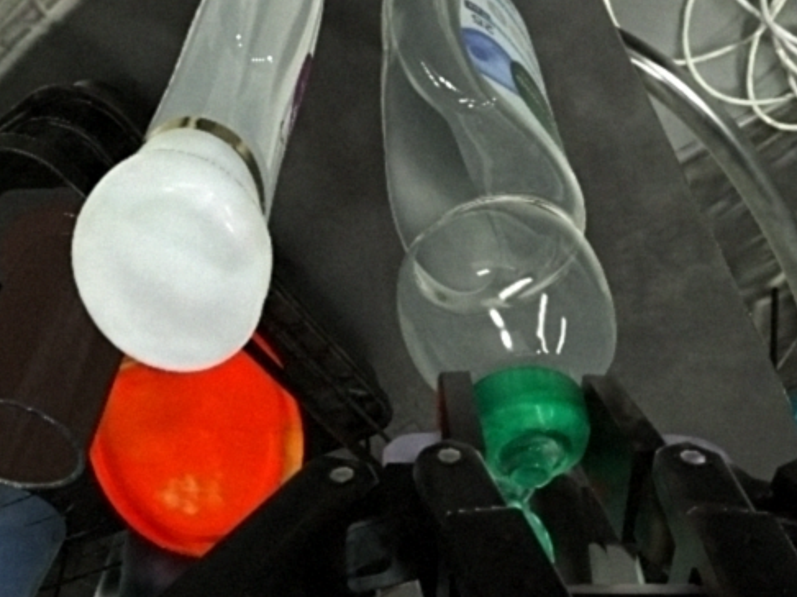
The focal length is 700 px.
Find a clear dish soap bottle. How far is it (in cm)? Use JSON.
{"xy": [540, 289], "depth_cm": 16.1}
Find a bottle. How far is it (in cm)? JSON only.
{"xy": [182, 277], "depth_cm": 17.6}
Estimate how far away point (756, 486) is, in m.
0.123
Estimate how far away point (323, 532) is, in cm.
10.6
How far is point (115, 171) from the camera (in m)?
0.164
